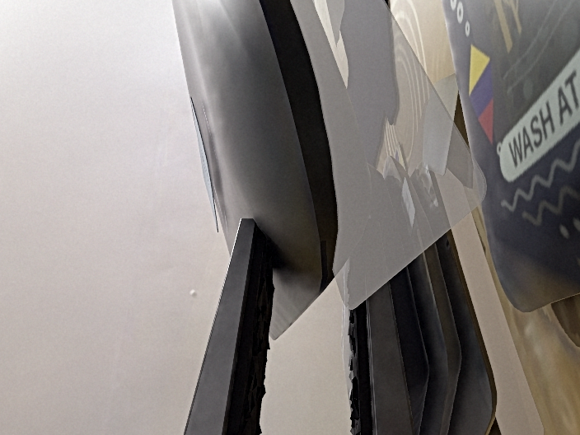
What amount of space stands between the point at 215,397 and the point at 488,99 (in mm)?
165

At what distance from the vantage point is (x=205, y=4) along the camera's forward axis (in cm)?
13.1

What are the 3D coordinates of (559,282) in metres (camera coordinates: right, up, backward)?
(0.089, -0.022, -0.178)

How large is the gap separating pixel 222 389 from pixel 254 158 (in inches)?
1.77

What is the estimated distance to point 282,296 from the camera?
0.149 metres

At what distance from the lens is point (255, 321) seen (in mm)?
110

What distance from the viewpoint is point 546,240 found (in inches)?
6.91

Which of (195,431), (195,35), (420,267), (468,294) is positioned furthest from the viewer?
(420,267)

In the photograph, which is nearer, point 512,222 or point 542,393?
point 512,222

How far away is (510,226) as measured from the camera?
0.654 ft

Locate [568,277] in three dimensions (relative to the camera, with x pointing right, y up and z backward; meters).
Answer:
(0.089, -0.019, -0.171)

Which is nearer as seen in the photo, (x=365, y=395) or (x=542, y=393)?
(x=365, y=395)

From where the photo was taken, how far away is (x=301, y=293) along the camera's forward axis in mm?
128

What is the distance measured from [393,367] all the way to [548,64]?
11.3 cm

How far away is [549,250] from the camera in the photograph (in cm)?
17.6

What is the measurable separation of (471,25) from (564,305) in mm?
118

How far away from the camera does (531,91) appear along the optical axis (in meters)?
0.172
